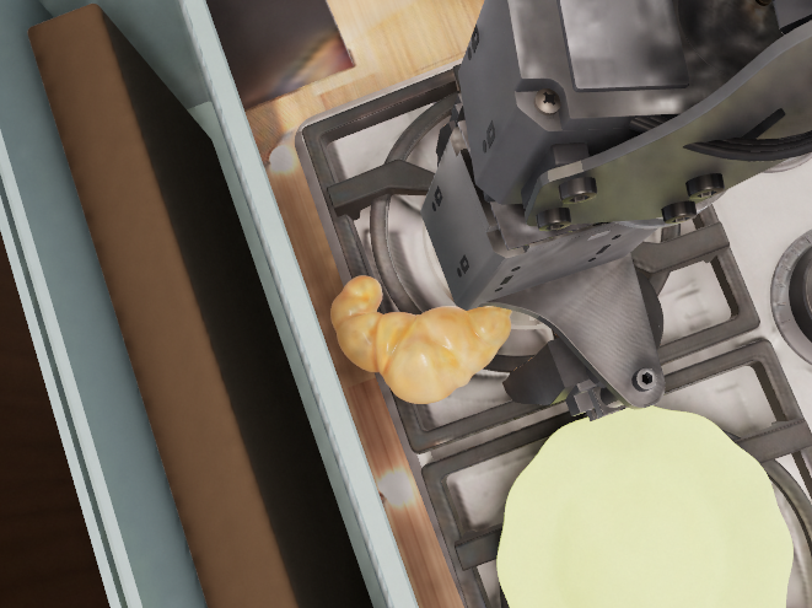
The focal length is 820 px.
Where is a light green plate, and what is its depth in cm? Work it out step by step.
Position in the image: (689, 591)
Edge pixels: (497, 556), (793, 556)
Size in pixels = 793 − 497 = 296 px
Actual size ≈ 9.7 cm
Distance = focal length × actual size ÷ size in pixels = 820 × 9.7 ÷ 296 = 26.9 cm
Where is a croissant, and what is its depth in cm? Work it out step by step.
Position in the image: (412, 343)
Edge pixels: (332, 326), (488, 362)
Size in pixels = √((488 − 332)² + (362 − 326)²) = 160 px
Actual size ≈ 5.6 cm
Distance = focal length × actual size ÷ size in pixels = 820 × 5.6 ÷ 160 = 28.7 cm
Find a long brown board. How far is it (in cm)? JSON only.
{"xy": [231, 505], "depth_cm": 18.9}
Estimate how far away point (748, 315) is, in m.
0.299
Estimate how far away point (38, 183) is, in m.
0.184
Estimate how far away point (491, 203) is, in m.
0.156
